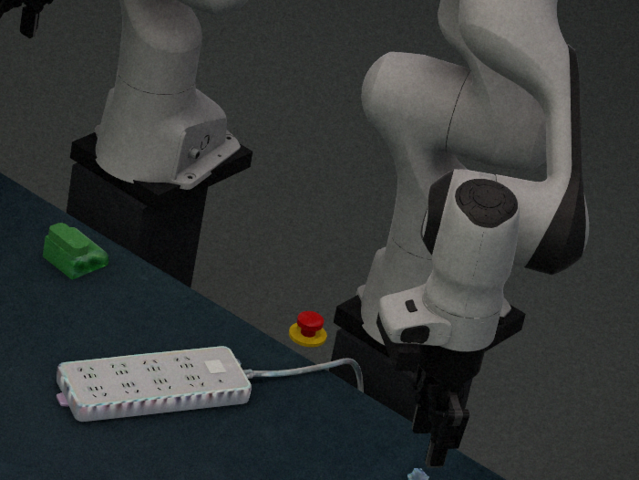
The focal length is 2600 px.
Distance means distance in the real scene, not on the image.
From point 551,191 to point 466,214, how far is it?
0.486 feet

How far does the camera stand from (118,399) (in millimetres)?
3215

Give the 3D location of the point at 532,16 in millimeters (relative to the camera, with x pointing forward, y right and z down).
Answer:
(2913, 239, -249)

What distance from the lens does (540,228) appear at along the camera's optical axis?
2.88 metres

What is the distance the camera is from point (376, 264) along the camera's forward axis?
344.9 cm

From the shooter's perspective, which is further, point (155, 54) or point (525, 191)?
point (155, 54)

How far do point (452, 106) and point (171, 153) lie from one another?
21.43 inches

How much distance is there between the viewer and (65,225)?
348.1 centimetres

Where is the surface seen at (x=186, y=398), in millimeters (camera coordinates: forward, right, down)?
(3247, -167, 198)

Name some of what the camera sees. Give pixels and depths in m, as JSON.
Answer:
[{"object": "green toy block", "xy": [60, 243], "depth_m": 3.459}, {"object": "white power strip", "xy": [153, 386], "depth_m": 3.249}]

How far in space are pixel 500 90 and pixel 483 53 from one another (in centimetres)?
28.3

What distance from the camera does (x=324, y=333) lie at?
409.1 cm

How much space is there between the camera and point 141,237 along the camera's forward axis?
12.053 feet

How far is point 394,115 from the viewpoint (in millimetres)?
3269

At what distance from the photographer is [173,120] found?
3.62m

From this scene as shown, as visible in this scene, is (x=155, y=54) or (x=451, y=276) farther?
(x=155, y=54)

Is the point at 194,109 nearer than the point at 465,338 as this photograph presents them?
No

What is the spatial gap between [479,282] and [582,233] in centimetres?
15.1
